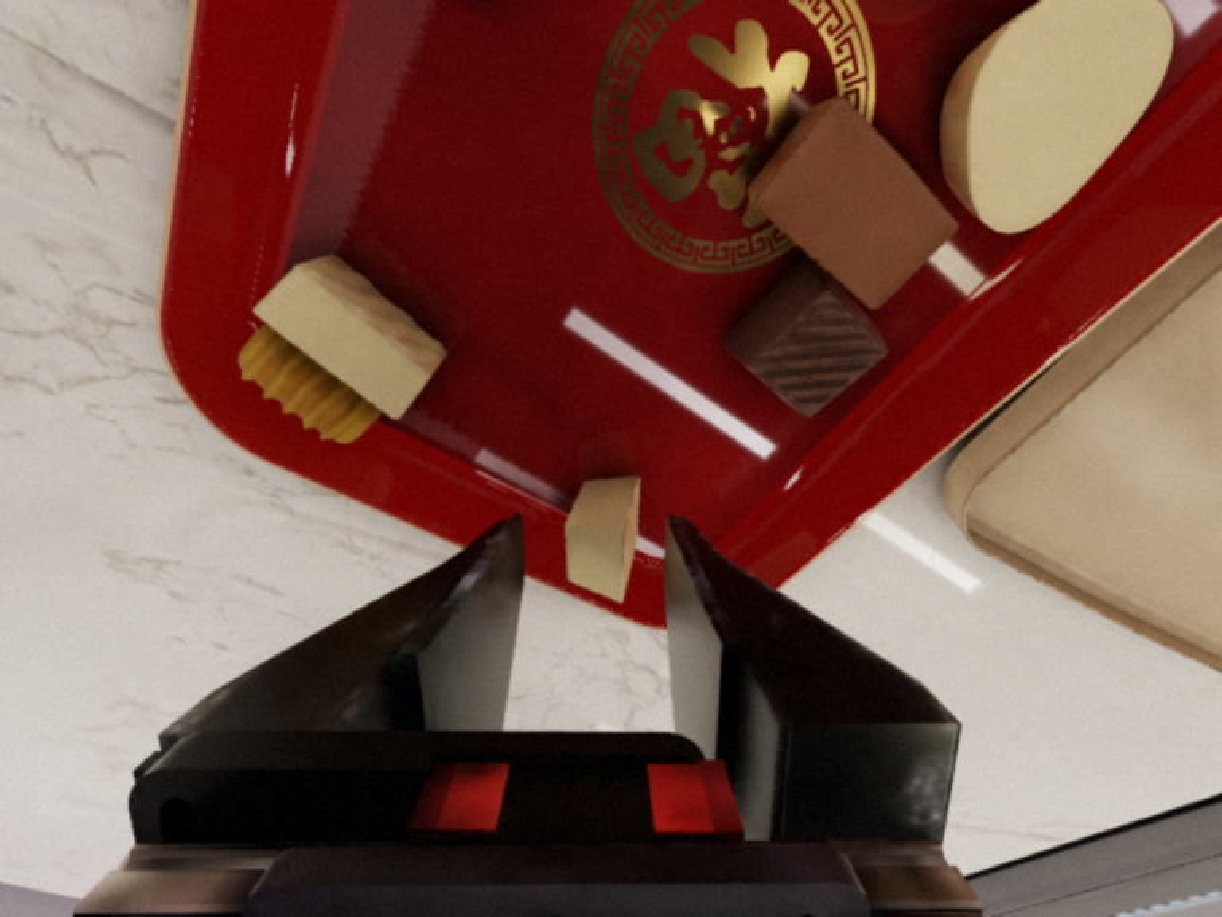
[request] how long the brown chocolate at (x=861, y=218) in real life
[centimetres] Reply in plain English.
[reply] Measured end to end, the brown chocolate at (x=861, y=218) is approximately 3.7 cm.
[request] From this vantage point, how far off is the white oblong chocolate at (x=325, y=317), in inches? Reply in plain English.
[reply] The white oblong chocolate at (x=325, y=317) appears at a camera distance of 4.2 in.
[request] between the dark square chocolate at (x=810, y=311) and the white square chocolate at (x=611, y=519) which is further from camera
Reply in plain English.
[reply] Of the two, the dark square chocolate at (x=810, y=311) and the white square chocolate at (x=611, y=519), the farther is the white square chocolate.
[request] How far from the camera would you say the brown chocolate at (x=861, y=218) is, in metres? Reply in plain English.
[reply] The estimated depth of the brown chocolate at (x=861, y=218) from the camera is 0.098 m.
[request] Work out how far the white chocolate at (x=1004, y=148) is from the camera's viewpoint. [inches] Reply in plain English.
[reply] The depth of the white chocolate at (x=1004, y=148) is 3.5 in.
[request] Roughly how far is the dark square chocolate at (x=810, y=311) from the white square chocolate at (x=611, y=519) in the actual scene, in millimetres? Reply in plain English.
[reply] The distance of the dark square chocolate at (x=810, y=311) from the white square chocolate at (x=611, y=519) is about 68 mm.
